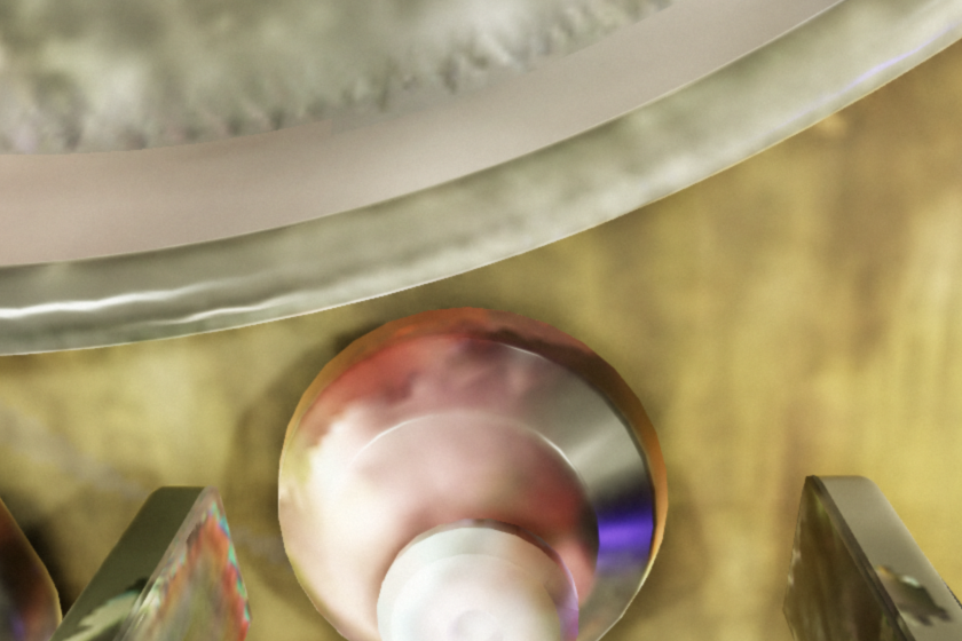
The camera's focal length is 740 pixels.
pixel (460, 278) forward separation from the jaw tips along the tool axis: 2.0 cm.
fingertip-to-pixel (838, 228) displacement: Right by 4.0 cm / up by 2.9 cm / forward by 2.0 cm.
tool-frame move to pixel (908, 329): Right by 5.0 cm / up by 1.7 cm / forward by 1.6 cm.
EE vertical move in image to aim at pixel (460, 278): Up.
